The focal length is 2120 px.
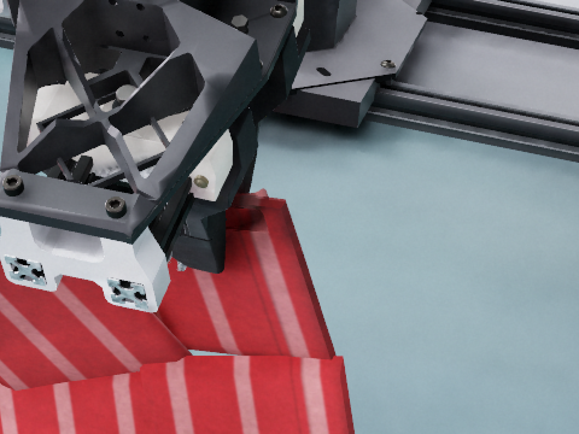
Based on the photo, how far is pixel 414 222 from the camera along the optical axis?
108.2 cm

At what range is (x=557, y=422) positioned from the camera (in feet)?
3.046

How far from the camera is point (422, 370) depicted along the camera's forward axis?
956 millimetres

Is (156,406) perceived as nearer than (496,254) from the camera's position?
Yes

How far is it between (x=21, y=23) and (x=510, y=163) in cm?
60.9

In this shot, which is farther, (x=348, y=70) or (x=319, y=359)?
(x=348, y=70)

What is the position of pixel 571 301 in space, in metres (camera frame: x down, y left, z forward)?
(0.041, -0.136, 1.024)

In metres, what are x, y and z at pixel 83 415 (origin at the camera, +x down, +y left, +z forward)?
(0.069, 0.072, 0.739)

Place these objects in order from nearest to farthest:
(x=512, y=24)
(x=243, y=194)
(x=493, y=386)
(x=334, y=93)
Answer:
(x=243, y=194), (x=493, y=386), (x=334, y=93), (x=512, y=24)

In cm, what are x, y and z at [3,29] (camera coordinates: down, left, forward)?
(-10.9, 16.6, 122.8)

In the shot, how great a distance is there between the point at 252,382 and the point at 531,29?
654 millimetres

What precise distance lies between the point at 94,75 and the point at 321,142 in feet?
1.848

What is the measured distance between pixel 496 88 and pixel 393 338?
0.303 m

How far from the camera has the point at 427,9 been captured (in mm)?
1323

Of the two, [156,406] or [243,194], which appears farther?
[156,406]

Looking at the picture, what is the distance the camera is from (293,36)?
612mm

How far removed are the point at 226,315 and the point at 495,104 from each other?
1.689 ft

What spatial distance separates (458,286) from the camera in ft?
3.372

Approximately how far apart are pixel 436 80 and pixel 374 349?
314 mm

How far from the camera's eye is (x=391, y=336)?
980mm

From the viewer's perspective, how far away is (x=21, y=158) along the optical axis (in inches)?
21.94

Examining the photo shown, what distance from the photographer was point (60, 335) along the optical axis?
716 mm

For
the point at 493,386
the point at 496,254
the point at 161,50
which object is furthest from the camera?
the point at 496,254
